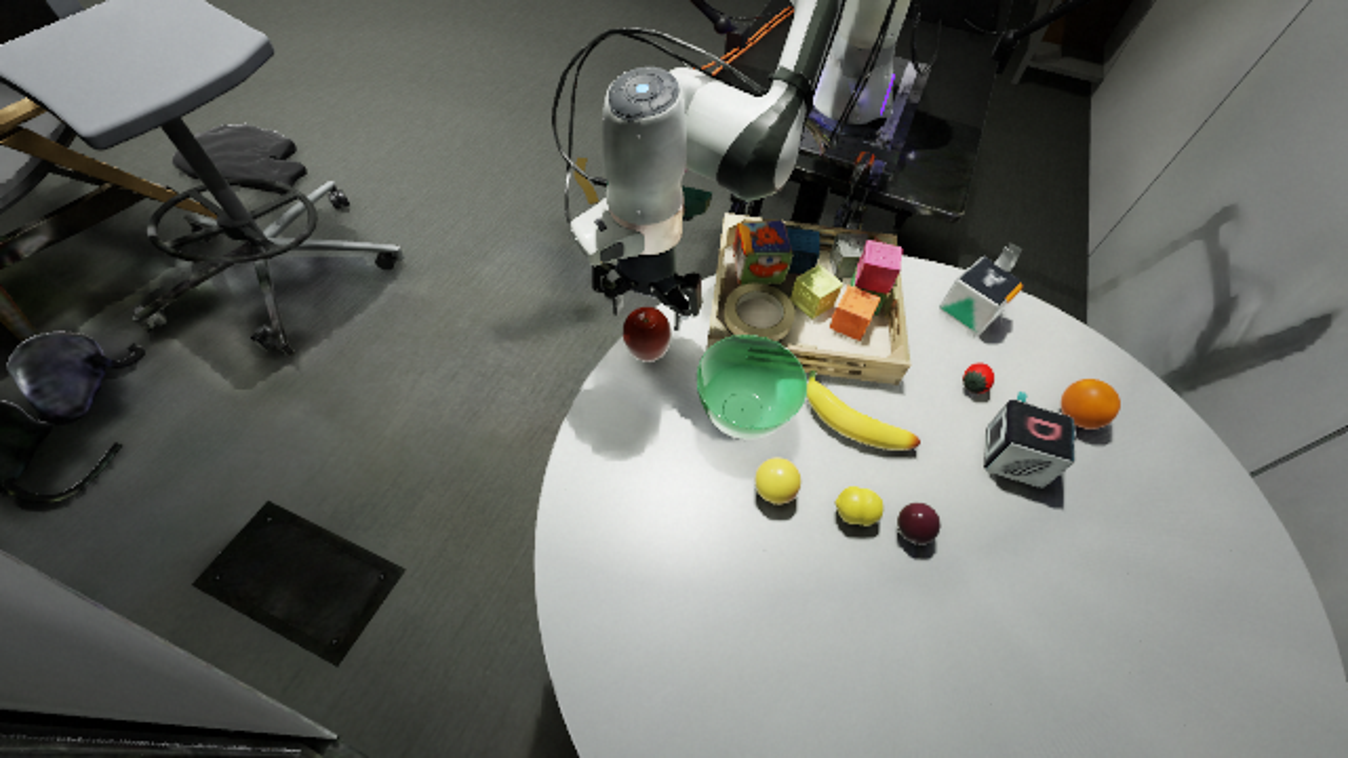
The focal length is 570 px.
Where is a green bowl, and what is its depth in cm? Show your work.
Location: (767, 373)
Opposite edges: (697, 387), (806, 387)
Apparent size = 806 - 697 = 109 px
Real size ≈ 14.9 cm
Distance from the camera = focal length * real size / apparent size = 570 * 14.9 / 109 = 77.9 cm
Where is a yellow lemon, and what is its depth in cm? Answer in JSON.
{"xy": [868, 506], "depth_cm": 71.2}
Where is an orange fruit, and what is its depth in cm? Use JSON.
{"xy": [1096, 413], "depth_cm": 79.4}
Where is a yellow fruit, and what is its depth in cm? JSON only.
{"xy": [778, 489], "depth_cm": 71.7}
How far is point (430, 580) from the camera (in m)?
1.383
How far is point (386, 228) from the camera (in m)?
2.071
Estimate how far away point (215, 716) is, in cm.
90.6
